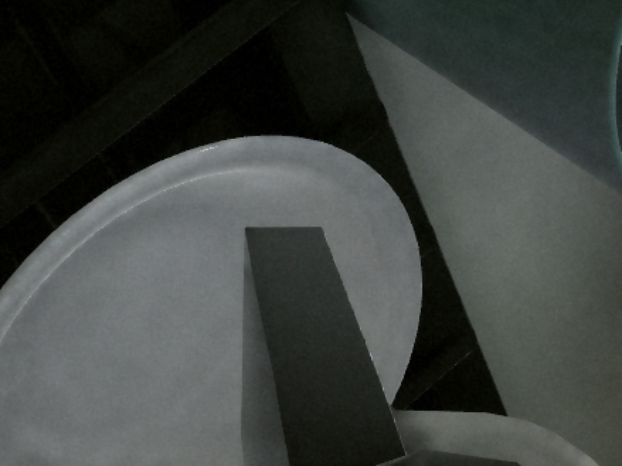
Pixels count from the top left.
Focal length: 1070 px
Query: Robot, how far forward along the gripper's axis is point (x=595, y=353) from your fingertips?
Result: 0.315 metres
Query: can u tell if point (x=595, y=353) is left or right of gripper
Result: right
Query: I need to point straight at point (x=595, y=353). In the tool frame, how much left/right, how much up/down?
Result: right 0.187 metres; down 0.172 metres
